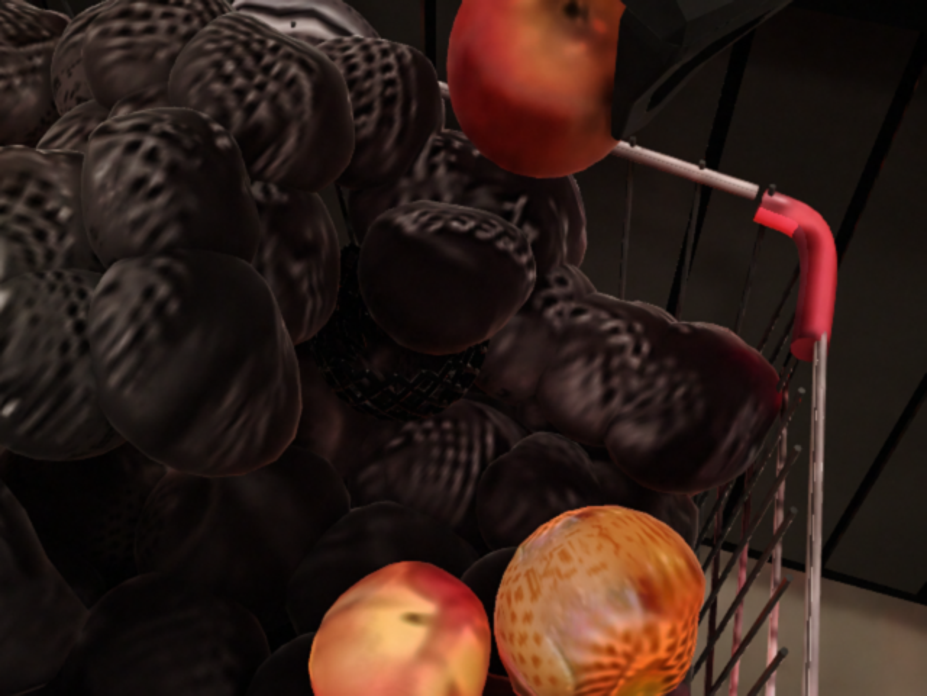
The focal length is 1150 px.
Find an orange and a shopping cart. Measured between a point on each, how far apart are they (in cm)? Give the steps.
Orange: at (604, 618), depth ~ 44.5 cm
Shopping cart: at (806, 315), depth ~ 54.0 cm
Difference in the image plane ~ 16.1 cm
Depth difference = 54.0 - 44.5 = 9.5 cm
Total distance = sqrt(difference in the image plane**2 + depth difference**2) = sqrt(16.1**2 + 9.5**2) = 18.7 cm
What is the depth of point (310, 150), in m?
0.514
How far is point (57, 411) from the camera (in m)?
0.469
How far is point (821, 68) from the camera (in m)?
0.655
